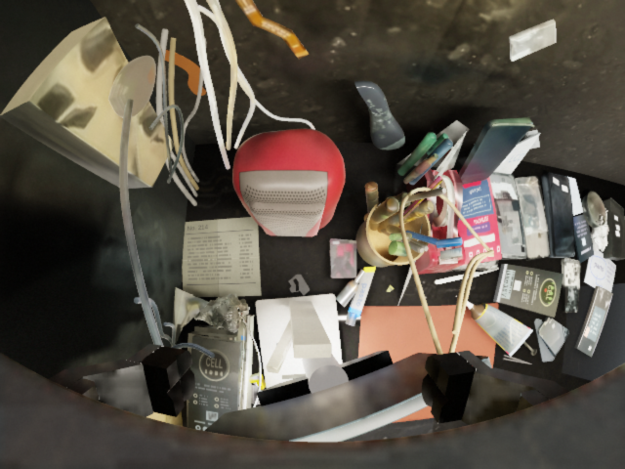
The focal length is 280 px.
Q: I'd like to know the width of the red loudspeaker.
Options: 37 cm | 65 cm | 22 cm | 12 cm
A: 12 cm
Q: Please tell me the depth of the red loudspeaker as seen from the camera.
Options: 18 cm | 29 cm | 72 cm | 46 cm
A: 29 cm
